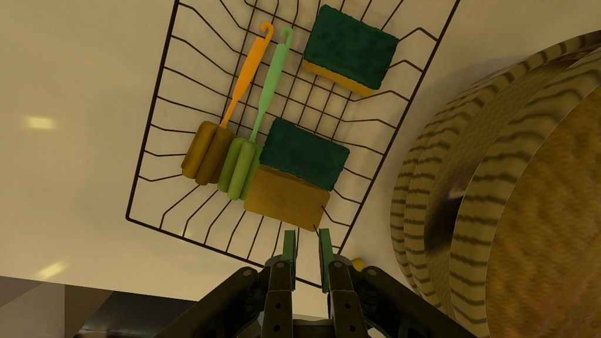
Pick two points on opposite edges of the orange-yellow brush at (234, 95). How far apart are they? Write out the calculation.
Real size ≈ 23.4 cm
Edges: (195, 182), (269, 22)
Size in the image = √((269 − 195)² + (182 − 22)²) = 176 px
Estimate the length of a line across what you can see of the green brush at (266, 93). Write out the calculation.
Real size ≈ 23.6 cm
Edges: (231, 199), (289, 26)
Size in the image = √((289 − 231)² + (199 − 26)²) = 182 px
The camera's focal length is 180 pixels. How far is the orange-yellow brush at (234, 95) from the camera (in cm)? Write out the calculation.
Depth = focal length × real size / size in the image = 180 × 23.4 / 176 = 23.9 cm
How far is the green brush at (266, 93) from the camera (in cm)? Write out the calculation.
Depth = focal length × real size / size in the image = 180 × 23.6 / 182 = 23.3 cm
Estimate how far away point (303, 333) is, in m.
0.070
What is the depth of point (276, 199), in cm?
24.8
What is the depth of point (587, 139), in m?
0.155
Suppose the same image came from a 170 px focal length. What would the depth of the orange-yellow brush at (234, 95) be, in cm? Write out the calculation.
Depth = focal length × real size / size in the image = 170 × 23.4 / 176 = 22.6 cm
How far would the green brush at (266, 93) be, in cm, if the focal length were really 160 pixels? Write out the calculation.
Depth = focal length × real size / size in the image = 160 × 23.6 / 182 = 20.7 cm
